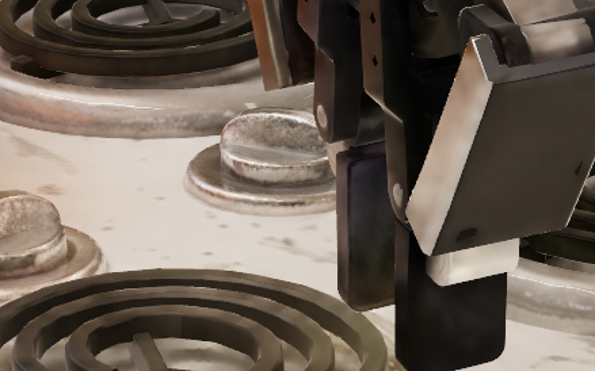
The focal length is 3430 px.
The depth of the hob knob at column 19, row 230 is 86.9 cm.
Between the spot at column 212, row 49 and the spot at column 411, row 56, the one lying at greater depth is the spot at column 212, row 49.
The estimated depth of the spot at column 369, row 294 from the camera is 73.2 cm.
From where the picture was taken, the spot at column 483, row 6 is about 63.9 cm away.
